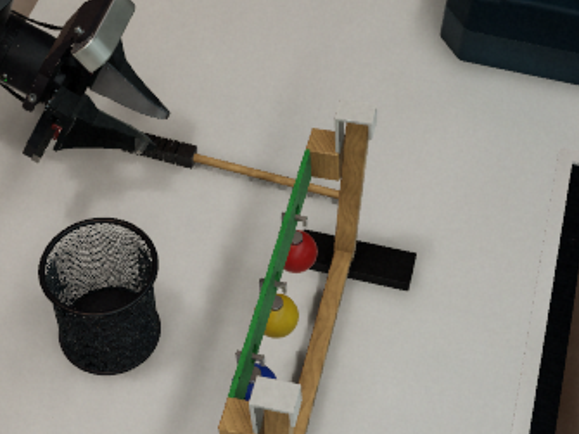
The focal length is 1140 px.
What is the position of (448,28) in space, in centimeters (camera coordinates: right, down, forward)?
(15.7, -18.6, 113.8)

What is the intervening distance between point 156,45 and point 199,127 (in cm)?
11.9

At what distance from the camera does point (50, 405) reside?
2.964ft

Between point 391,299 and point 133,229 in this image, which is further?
point 391,299

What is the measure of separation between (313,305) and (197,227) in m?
0.129

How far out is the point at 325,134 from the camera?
878mm

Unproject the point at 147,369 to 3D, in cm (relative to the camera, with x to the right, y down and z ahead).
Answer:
(-11.5, 12.3, 92.6)

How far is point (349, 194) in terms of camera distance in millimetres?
909

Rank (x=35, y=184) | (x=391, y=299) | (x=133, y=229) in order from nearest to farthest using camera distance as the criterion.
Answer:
(x=133, y=229)
(x=391, y=299)
(x=35, y=184)

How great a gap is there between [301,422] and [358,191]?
0.606 feet

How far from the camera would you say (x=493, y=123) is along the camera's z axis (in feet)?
3.594

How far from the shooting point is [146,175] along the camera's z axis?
104.7 cm

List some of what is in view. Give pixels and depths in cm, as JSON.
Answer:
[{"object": "green crossbar", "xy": [320, 144], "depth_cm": 87.2}, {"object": "pole", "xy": [185, 153], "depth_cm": 104.3}, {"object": "black basket", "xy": [108, 355], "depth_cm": 89.7}]

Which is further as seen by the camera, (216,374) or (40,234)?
(40,234)

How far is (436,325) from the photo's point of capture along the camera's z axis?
3.145 feet

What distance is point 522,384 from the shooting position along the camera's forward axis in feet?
3.039

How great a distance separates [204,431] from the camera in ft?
2.935

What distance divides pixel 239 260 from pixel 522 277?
0.243 meters
